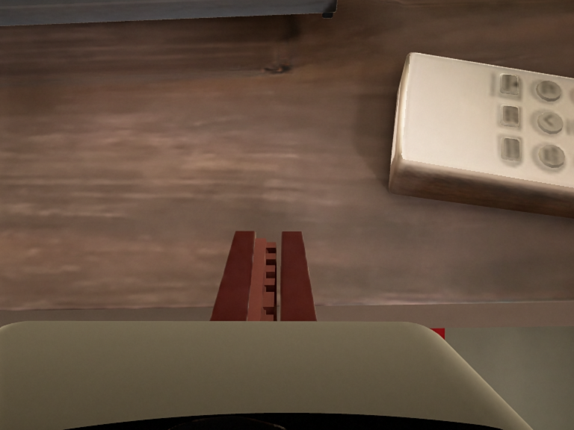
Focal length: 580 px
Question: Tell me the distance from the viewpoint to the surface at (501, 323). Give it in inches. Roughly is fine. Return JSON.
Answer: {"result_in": 9}

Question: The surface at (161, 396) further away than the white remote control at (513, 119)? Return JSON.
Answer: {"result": false}

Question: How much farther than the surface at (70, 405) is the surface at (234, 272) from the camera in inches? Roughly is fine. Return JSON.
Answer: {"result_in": 3}

